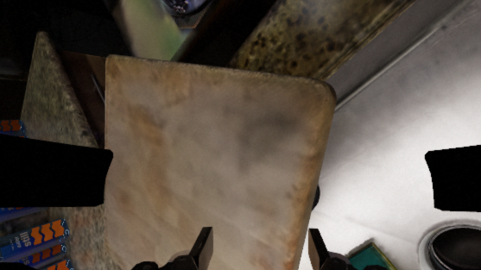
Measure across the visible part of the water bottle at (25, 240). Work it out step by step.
Physical span ≈ 6.9 cm
Endpoints: (22, 230), (30, 255)
Span in pixels = √((30 − 22)² + (255 − 230)²) = 26 px
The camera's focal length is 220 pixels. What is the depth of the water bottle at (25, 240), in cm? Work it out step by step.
Depth = focal length × physical span / span in pixels = 220 × 6.9 / 26 = 58.4 cm
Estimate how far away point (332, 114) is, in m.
0.198
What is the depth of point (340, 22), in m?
0.197
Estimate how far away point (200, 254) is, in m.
0.138
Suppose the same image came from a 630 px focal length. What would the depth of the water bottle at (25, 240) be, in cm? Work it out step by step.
Depth = focal length × physical span / span in pixels = 630 × 6.9 / 26 = 167.2 cm
